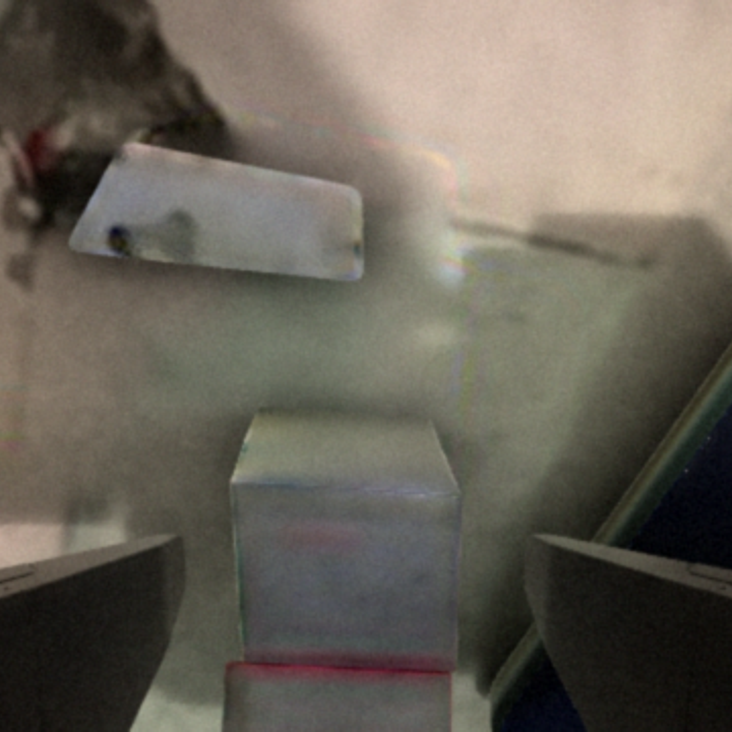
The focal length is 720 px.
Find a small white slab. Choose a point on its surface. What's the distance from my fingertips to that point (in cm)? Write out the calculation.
Where the fingertips would meet: at (355, 554), depth ≈ 12.9 cm
Small white slab: at (169, 184), depth ≈ 12.8 cm
Ahead = object depth - fingertip depth = 12.8 - 12.9 = -0.1 cm
Right of the fingertips ≈ -3.3 cm
Down from the fingertips ≈ -6.6 cm
Straight-line distance = √(ahead² + right² + down²) = √((-0.1)² + (-3.3)² + (-6.6)²) = 7.4 cm
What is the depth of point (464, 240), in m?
0.15
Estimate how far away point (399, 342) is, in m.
0.15
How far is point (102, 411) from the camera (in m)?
0.16
